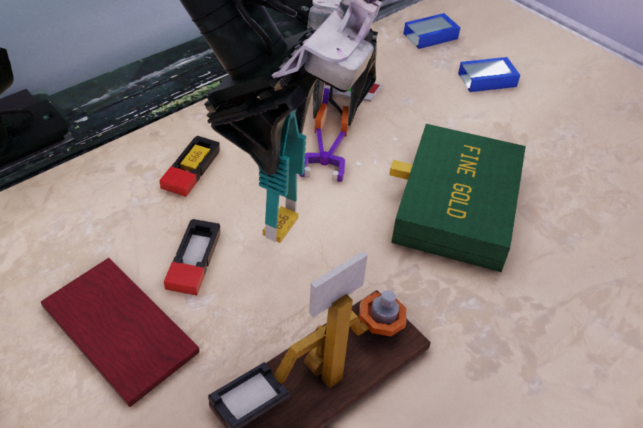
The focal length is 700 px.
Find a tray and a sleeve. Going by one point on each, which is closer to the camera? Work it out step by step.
Tray: at (198, 253), depth: about 77.7 cm
Sleeve: at (473, 82), depth: about 99.2 cm
Depths: 77.7 < 99.2
Answer: tray
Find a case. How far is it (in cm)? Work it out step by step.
Location: (472, 189)
Edges: (406, 184), (515, 209)
Span in the image = sqrt((515 - 406)^2 + (209 - 184)^2) = 112 px
Real span: about 12.4 cm
Distance = focal length * real span / span in the image = 700 * 12.4 / 112 = 77.5 cm
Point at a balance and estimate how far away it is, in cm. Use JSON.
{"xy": [361, 342], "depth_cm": 68.7}
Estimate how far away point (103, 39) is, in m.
1.080
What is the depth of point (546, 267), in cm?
77.6
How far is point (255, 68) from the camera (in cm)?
58.3
